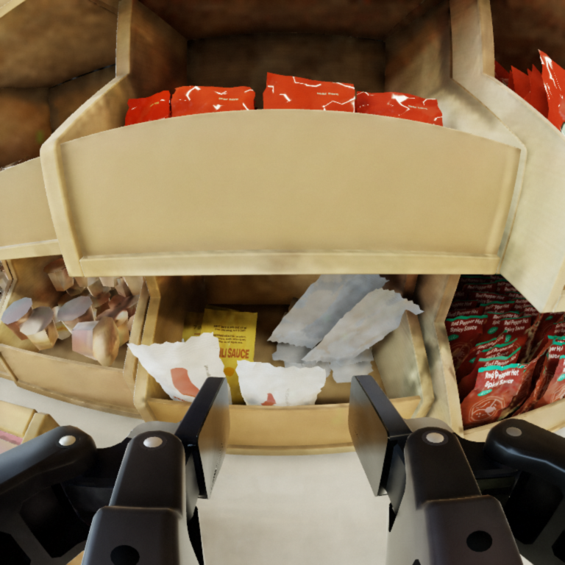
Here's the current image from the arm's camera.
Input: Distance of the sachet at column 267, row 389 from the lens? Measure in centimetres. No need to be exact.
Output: Estimated at 12 centimetres.
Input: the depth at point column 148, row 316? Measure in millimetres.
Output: Looks like 157 millimetres.
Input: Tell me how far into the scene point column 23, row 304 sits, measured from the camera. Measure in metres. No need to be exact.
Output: Approximately 0.17 metres.
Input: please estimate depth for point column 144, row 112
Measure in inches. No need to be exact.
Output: 4 inches from the camera.
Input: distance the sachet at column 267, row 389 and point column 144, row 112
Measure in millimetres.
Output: The distance is about 134 millimetres.
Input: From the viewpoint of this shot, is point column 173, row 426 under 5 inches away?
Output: yes
